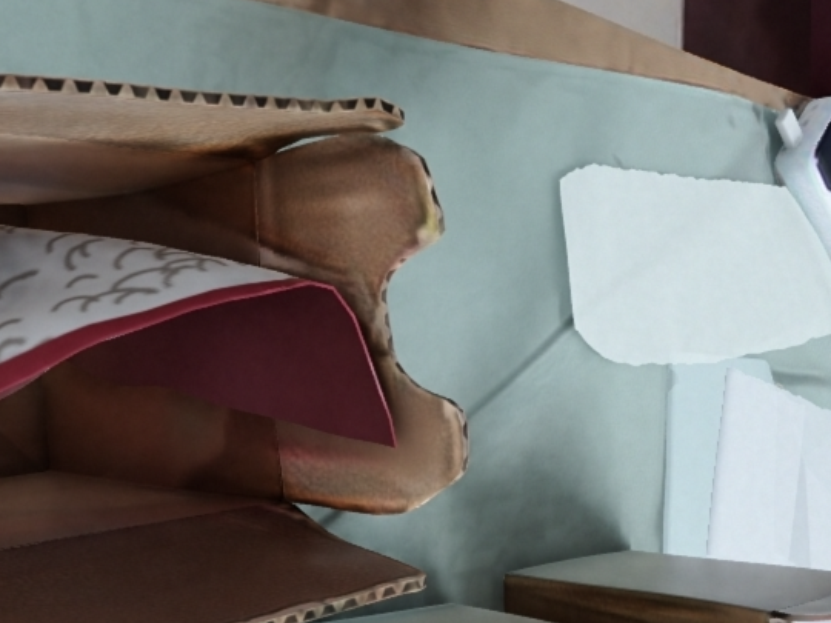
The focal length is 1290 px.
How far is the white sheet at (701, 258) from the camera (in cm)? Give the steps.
True size ≈ 10.4 cm
Edge pixels: (699, 178), (704, 362)
Size in pixels = sqrt((704 - 699)^2 + (362 - 178)^2) = 184 px
Depth = focal length * true size / size in pixels = 1290 * 10.4 / 184 = 72.9 cm
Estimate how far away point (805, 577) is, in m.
0.594
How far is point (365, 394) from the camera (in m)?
0.335
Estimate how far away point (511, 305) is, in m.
0.635
